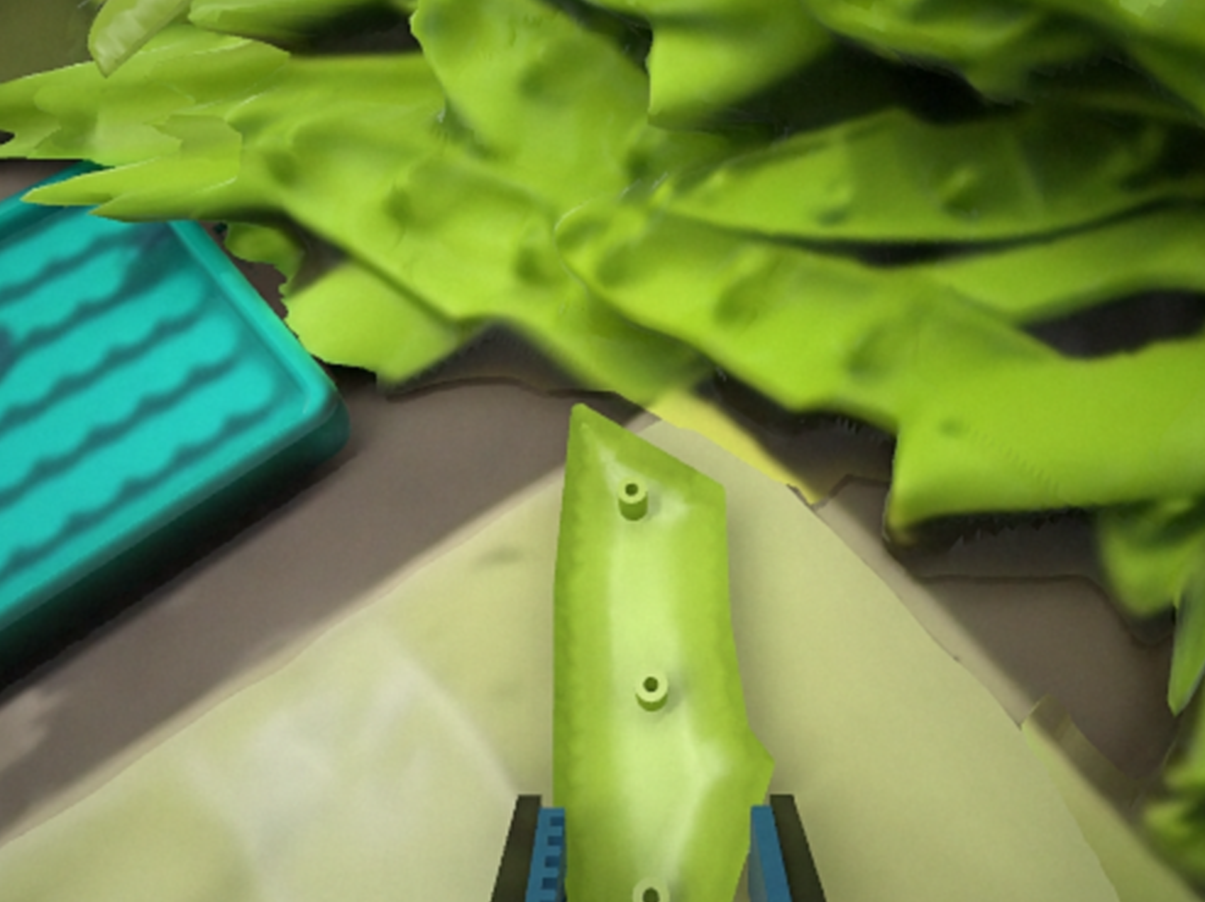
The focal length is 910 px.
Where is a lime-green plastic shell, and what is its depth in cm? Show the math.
Location: (668, 761)
Edges: (553, 708), (744, 708)
Size in the image = 744 - 553 = 191 px
Real size ~ 3.2 cm
Distance from the camera = focal length * real size / size in the image = 910 * 3.2 / 191 = 15.2 cm
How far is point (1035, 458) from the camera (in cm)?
17.7
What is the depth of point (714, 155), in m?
0.202
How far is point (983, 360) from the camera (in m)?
0.196
